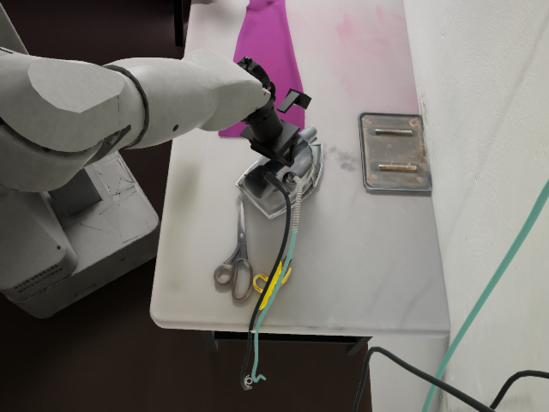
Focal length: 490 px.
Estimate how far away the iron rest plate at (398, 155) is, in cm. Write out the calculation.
True size ≈ 15.6 cm
Edges: (361, 155), (425, 150)
Size in the image = √((425 − 361)² + (155 − 150)²) = 64 px
Distance from the camera = focal length × true size ÷ size in the image = 490 × 15.6 ÷ 64 = 119.4 cm
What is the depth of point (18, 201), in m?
1.364
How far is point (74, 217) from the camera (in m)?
1.581
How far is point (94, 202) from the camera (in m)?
1.596
